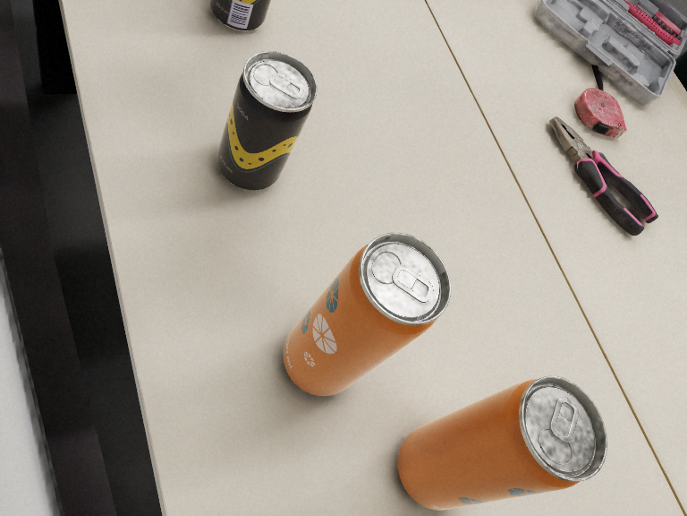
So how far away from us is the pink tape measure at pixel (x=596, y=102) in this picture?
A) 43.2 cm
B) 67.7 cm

B)

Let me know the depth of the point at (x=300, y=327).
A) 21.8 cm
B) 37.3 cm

B)

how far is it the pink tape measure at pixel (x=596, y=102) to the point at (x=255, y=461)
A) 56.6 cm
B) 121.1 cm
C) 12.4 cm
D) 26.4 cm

A)

